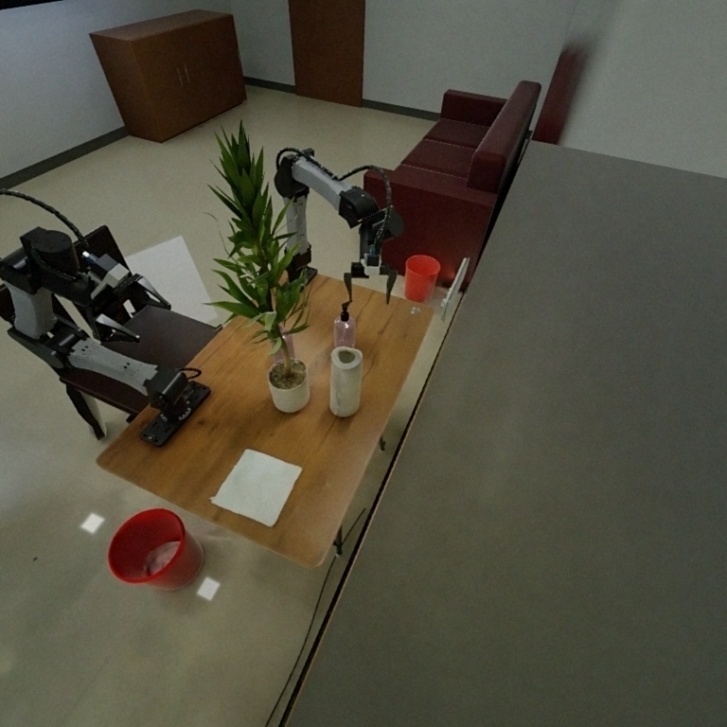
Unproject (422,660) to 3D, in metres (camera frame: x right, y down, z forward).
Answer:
(0.197, 0.988, 1.284)

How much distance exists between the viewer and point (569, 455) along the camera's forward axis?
1786 millimetres

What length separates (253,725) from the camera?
3.828ft

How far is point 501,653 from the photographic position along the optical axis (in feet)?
4.274

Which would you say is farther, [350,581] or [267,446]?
[350,581]

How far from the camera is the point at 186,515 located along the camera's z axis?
155.1cm

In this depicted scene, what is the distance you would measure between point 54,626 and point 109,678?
275mm

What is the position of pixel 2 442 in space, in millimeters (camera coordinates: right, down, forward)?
(-1611, 353, 1721)

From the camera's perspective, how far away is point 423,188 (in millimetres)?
2129

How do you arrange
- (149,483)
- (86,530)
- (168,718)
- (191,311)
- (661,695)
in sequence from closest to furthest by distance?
(149,483) → (168,718) → (661,695) → (86,530) → (191,311)

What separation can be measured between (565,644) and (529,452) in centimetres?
72.7

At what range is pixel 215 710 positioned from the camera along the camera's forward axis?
118.5 cm

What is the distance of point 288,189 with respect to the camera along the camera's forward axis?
1067mm

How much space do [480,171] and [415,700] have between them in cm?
231.9

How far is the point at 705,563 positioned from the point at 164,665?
6.596 ft

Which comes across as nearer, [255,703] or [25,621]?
[255,703]

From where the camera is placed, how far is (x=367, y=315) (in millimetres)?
1309
